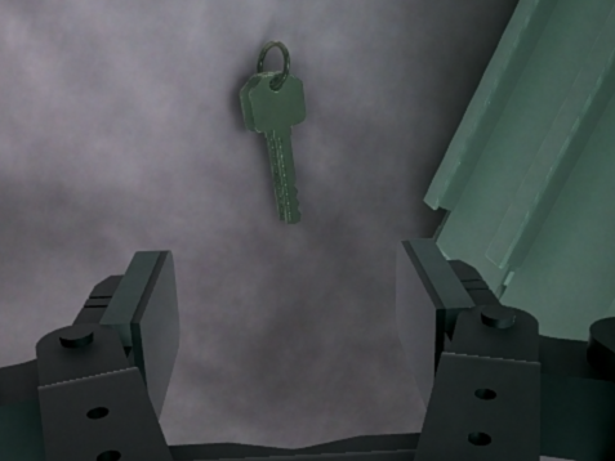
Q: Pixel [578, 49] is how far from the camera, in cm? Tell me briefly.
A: Depth: 26.8 cm.
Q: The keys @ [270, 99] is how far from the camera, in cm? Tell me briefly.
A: Depth: 27.0 cm.
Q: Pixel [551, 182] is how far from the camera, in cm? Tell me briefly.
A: Depth: 25.0 cm.
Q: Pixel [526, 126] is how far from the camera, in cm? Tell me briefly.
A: Depth: 28.2 cm.
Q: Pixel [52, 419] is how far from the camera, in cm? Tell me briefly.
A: Depth: 8.4 cm.
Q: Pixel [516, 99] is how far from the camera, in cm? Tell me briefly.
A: Depth: 29.4 cm.
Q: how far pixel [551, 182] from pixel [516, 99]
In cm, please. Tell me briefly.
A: Around 5.6 cm.
